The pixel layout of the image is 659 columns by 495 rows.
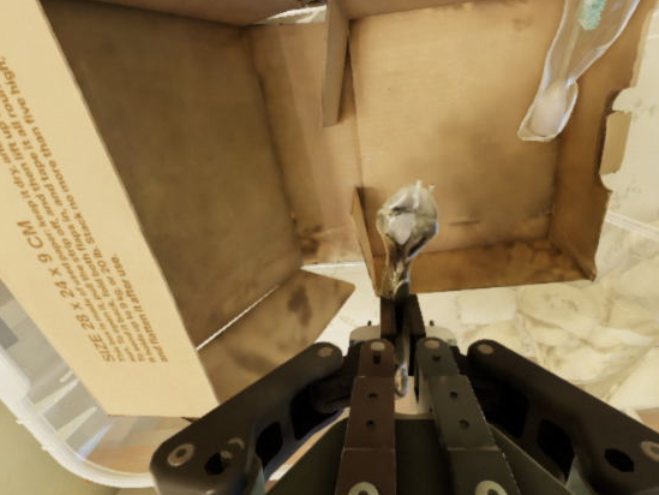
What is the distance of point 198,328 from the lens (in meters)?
0.315

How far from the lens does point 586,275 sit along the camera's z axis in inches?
11.90

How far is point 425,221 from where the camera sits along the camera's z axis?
0.128 meters

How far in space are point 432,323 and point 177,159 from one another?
252 mm

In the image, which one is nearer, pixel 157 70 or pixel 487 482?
pixel 487 482

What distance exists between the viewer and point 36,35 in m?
0.157

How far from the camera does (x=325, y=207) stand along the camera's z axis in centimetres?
40.6

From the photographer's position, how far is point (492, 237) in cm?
39.2

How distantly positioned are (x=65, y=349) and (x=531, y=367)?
0.891 feet

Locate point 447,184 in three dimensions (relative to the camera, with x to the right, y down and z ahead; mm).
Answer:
(153, -80, 374)

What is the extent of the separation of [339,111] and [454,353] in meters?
0.320

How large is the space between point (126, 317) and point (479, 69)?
0.383 metres

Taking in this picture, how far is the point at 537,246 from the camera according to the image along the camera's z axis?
14.46 inches

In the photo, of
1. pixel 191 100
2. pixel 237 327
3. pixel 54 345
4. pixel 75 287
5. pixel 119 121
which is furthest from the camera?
pixel 237 327

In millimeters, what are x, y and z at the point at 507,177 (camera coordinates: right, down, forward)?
(225, -88, 357)

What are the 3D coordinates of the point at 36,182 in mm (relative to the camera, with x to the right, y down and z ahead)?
(-139, -32, 182)

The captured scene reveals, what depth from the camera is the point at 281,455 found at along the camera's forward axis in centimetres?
10.0

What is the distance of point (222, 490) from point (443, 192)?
0.373 meters

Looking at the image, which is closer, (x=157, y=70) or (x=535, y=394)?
(x=535, y=394)

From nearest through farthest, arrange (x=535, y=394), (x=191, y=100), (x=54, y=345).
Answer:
(x=535, y=394) < (x=54, y=345) < (x=191, y=100)

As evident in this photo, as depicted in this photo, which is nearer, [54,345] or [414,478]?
[414,478]

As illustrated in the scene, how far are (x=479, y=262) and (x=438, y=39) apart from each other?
0.254m

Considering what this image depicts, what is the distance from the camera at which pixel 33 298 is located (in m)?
0.218
